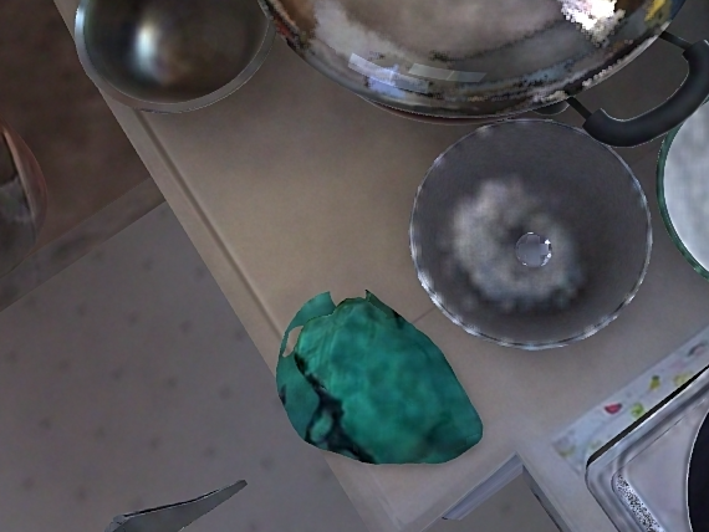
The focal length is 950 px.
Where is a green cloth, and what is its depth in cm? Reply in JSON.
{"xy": [346, 382], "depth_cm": 73.7}
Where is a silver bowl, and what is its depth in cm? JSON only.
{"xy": [576, 256], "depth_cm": 77.6}
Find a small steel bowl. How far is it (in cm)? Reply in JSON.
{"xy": [173, 34], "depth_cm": 90.3}
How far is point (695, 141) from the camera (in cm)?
76.0
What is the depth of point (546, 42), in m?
0.611
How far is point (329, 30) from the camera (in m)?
0.638
